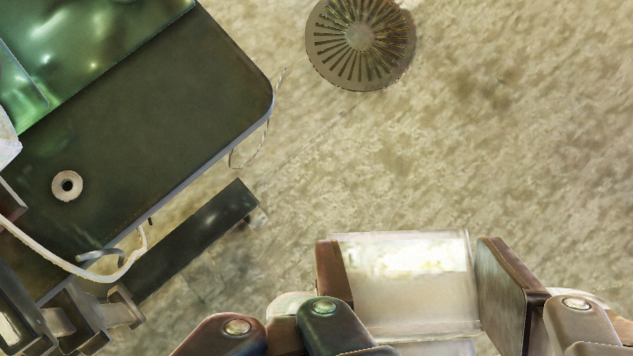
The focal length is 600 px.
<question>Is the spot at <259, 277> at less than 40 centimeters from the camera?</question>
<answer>no</answer>
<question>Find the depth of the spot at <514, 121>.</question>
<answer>114.8 centimeters</answer>
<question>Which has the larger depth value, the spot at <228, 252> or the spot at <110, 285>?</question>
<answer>the spot at <228, 252></answer>
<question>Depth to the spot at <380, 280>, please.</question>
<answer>16.8 centimeters</answer>
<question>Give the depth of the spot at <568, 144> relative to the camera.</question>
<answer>114.4 centimeters</answer>
